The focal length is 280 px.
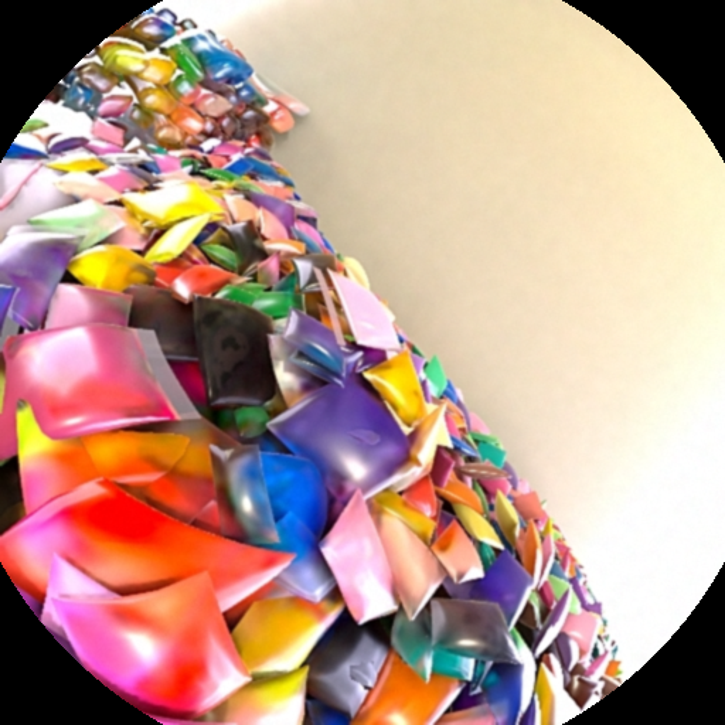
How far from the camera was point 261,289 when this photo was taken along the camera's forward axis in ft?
0.712

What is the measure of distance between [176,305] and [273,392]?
84 mm

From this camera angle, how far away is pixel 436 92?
52.4 centimetres

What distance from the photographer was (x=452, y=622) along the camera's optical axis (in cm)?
8.2

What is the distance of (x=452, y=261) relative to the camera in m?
0.588

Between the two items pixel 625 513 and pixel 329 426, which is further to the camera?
pixel 625 513

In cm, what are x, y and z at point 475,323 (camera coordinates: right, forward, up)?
(24.9, 59.4, 8.6)

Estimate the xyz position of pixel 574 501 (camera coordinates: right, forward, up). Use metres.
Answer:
(0.595, 0.578, -0.392)

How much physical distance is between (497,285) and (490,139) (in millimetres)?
403

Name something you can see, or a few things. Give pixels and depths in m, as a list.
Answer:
- small black bag [242,341]: 0.153 m
- small purple bag [64,245]: 0.085 m
- small yellow bag [121,275]: 0.122 m

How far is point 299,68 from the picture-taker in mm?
584

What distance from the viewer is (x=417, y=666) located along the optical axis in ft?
0.206

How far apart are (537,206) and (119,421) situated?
2.568 feet

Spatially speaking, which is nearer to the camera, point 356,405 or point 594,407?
point 356,405

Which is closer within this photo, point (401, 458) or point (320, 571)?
point (320, 571)

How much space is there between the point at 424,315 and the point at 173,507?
60.0cm

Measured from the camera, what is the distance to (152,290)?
139 mm

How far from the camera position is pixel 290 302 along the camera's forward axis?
211 mm
